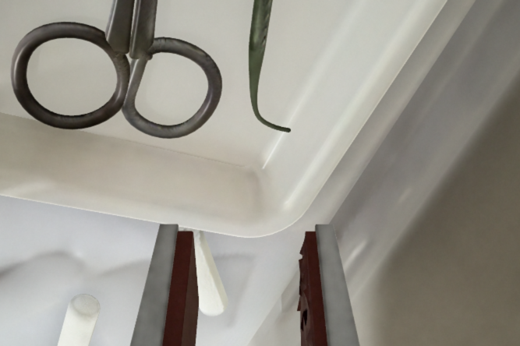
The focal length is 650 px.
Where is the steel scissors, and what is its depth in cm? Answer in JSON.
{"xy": [144, 30], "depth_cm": 14.3}
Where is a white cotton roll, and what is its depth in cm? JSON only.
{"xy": [79, 322], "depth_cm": 20.1}
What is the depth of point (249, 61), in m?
0.153
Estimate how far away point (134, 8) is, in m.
0.143
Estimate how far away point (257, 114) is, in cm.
16.5
